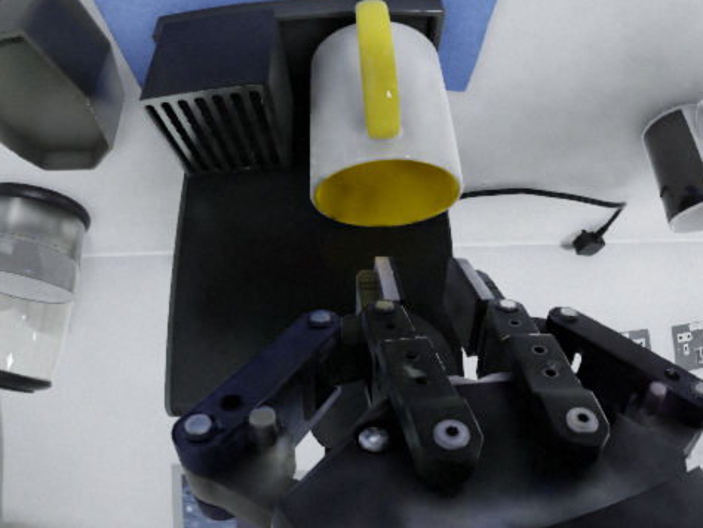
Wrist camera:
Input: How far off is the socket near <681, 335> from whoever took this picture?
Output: Maybe 62 cm.
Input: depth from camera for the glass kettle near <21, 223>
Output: The camera is 39 cm from the glass kettle near <21, 223>.
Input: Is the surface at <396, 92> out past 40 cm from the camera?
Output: No.
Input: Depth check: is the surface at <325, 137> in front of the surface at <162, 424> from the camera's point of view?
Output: Yes.
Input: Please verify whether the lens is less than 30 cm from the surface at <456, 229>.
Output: No.
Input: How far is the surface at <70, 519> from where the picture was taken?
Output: Roughly 51 cm.
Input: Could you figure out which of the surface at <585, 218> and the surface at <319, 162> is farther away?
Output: Looks like the surface at <585, 218>.
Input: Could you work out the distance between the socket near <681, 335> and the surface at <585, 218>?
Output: Approximately 32 cm.
